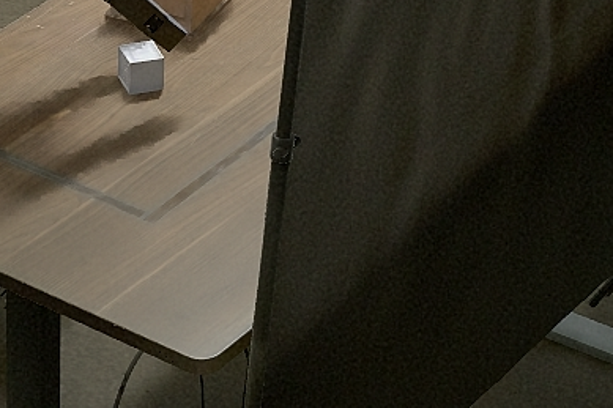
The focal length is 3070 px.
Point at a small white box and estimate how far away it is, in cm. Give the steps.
Location: (139, 65)
Endpoints: (141, 42), (141, 92)
Size in the image = 92 - 42 = 50 px
Actual size ≈ 7.4 cm
Distance = focal length * actual size / size in the image = 3070 * 7.4 / 50 = 454.4 cm
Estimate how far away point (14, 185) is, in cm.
424.4
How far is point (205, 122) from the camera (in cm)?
439.1
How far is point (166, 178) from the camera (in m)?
4.262
